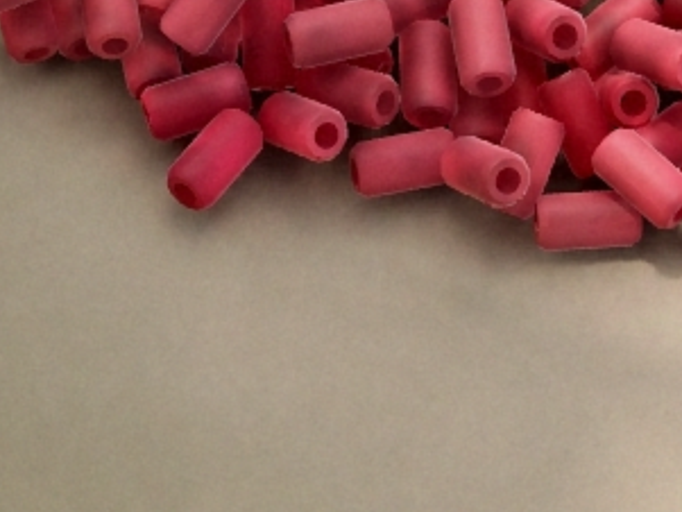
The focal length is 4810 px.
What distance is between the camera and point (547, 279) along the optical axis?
18.93 inches

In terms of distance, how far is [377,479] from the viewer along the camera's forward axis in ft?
1.531

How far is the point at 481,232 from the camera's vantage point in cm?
48.4

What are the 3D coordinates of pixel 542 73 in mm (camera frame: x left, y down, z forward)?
(-21, -19, 489)

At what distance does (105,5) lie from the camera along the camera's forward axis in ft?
1.592

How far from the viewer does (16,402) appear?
47.0cm

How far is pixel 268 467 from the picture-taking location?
46.7 centimetres

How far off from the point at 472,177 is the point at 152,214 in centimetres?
3.3

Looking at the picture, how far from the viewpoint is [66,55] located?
19.33 inches

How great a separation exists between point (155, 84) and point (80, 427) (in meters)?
0.041

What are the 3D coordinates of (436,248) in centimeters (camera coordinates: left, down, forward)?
(-1.0, -0.1, 48.2)

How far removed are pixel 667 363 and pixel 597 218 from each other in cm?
1.6

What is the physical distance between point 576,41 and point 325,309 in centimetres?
3.7

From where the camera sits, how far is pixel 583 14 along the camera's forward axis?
50.0cm

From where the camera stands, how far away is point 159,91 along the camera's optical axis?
1.591ft

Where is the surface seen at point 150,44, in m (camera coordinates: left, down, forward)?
(0.019, -0.021, 0.488)
